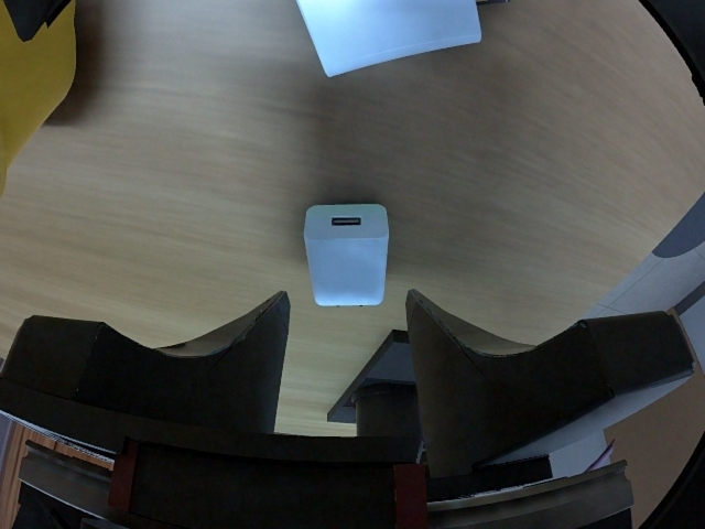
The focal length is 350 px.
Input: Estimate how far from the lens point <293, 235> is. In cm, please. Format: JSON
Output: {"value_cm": 17.4}
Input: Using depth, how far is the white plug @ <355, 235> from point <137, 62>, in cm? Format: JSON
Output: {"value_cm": 11.5}
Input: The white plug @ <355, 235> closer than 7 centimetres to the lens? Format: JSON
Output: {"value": false}
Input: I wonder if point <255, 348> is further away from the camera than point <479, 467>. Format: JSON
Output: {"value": true}
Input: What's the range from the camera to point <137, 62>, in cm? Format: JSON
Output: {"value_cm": 10.1}
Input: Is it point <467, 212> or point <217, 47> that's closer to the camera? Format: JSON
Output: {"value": "point <217, 47>"}
